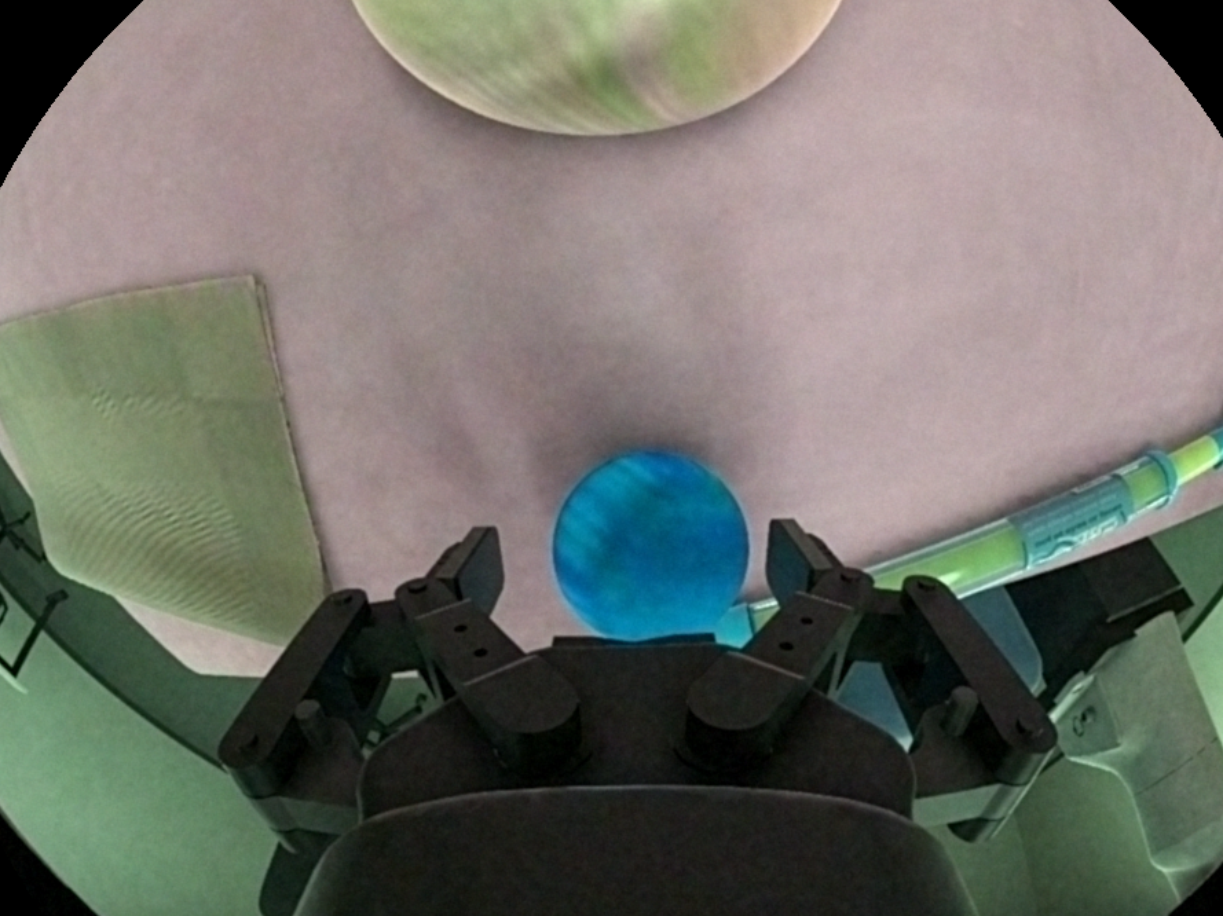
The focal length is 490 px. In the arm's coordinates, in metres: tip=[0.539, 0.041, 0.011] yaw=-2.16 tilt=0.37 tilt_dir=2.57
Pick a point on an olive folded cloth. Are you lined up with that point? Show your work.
Olive folded cloth: at (120, 477)
Going straight down, the gripper lands at: (632, 483)
Gap right in the picture ≈ -0.280 m
Gap up in the picture ≈ 0.025 m
Picture right, in the arm's axes = (cos(yaw), sin(yaw)) = (cos(-2.16), sin(-2.16)) = (-0.556, -0.831)
Picture up, in the arm's axes = (-sin(yaw), cos(yaw)) = (0.831, -0.556)
Move = gap right · picture right + gap up · picture up = -0.280 · (-0.556, -0.831) + 0.025 · (0.831, -0.556) = (0.176, 0.219) m
New position = tip + move = (0.539, 0.041) + (0.176, 0.219) = (0.715, 0.260) m
Distance to move = √(0.176² + 0.219²) = 0.281 m
Lined up (within 0.02 m)? 0.281 ≥ 0.02, so no
